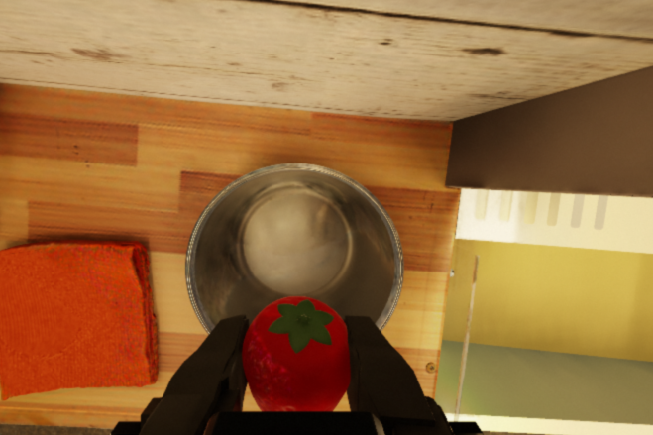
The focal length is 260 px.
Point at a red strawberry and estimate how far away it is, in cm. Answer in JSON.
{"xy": [295, 370], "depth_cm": 8.2}
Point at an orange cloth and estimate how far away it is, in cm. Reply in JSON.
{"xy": [58, 336], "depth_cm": 17.8}
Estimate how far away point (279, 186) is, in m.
0.180
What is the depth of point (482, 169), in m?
0.151
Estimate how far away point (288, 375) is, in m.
0.082
